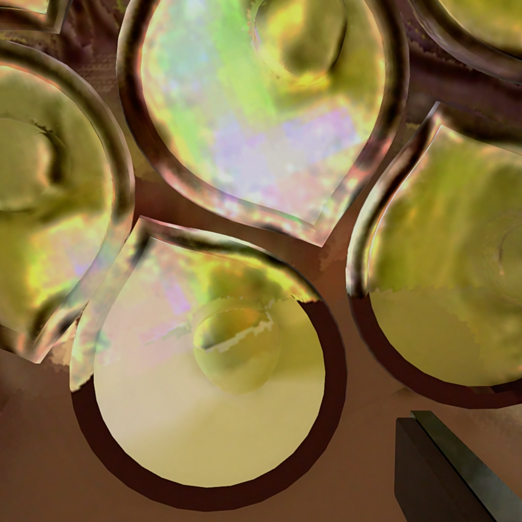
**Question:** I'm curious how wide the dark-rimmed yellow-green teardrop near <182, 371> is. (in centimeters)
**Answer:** 6.9 centimeters.

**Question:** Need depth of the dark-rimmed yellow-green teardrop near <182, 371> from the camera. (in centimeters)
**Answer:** 12.2 centimeters.

